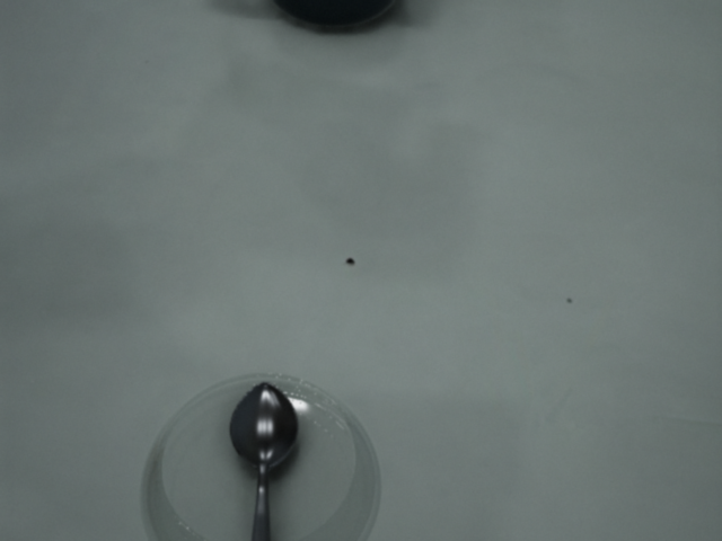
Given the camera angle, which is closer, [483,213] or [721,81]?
[483,213]

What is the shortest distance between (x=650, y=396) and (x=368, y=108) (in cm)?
22.9

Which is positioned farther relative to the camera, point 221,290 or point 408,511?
point 221,290

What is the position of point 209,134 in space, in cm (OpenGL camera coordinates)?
(-8.5, 7.6, -47.2)

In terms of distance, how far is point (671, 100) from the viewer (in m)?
0.509

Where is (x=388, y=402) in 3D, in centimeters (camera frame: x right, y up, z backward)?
(1.2, -5.7, -36.3)

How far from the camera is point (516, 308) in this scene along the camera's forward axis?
400 mm

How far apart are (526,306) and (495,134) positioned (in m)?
0.125

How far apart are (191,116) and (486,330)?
21.4 centimetres

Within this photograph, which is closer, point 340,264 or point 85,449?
point 85,449

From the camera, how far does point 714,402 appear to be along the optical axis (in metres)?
0.369

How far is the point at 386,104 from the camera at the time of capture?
0.496 m

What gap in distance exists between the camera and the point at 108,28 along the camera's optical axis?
1.755 feet

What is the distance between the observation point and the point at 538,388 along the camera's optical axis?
0.371 metres

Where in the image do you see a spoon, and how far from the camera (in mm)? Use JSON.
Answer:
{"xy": [269, 435], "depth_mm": 345}

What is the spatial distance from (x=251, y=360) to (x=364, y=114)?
181 millimetres

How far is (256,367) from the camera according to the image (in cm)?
37.2

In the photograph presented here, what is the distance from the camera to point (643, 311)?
0.401m
